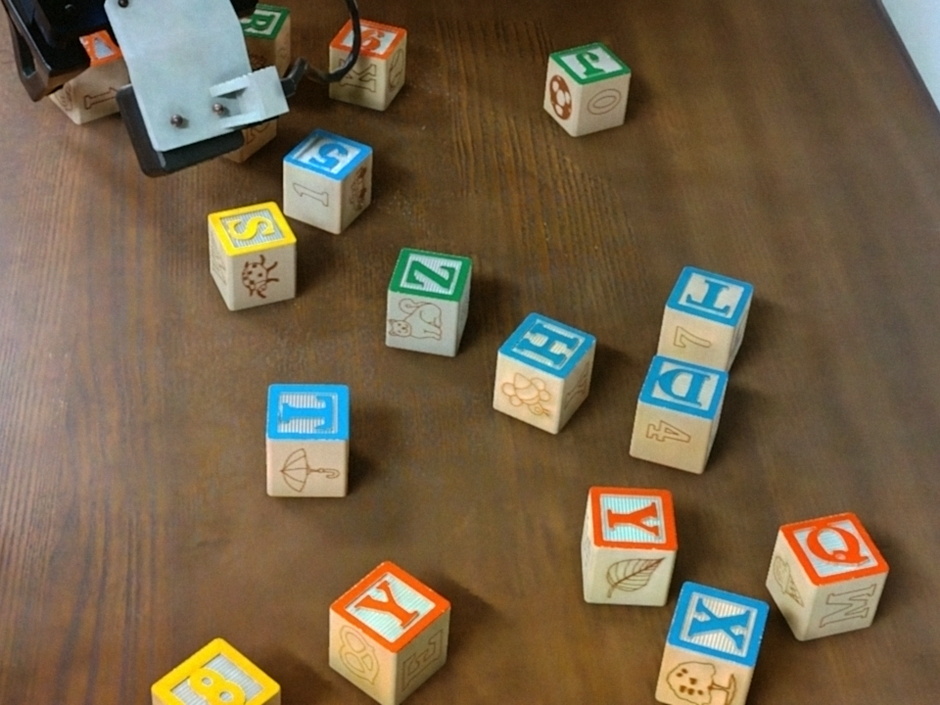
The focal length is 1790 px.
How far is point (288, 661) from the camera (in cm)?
61.6
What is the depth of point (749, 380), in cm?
73.8
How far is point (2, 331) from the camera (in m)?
0.74
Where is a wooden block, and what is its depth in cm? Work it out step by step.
Location: (594, 103)
Edge pixels: (582, 135), (592, 44)
Span in the image = √((592 - 582)² + (135 - 44)²) = 92 px
Real span ≈ 4.6 cm
Depth = focal length · real span / span in the image = 1790 · 4.6 / 92 = 89.5 cm
